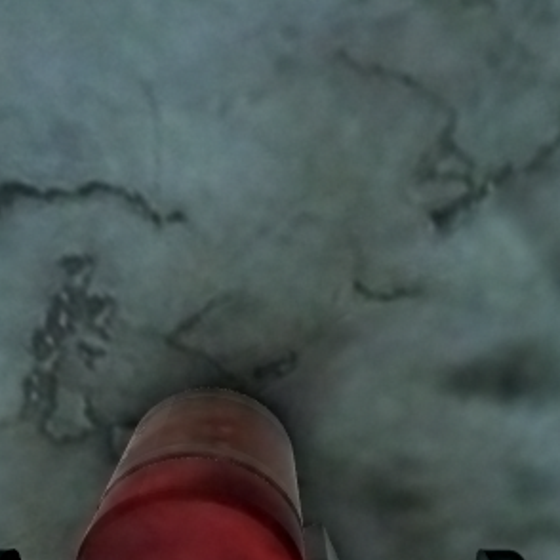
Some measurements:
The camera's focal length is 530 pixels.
The depth of the red lid jar at (212, 427) is 4.5 in.
In this image, the depth of the spot at (460, 23) is roughly 5.0 in.
From where the picture was taken, the spot at (212, 164) is about 5.2 in away.
From the lens, the spot at (208, 197) is about 5.3 in away.
Measured from the camera, the spot at (237, 12) is 5.0 in away.
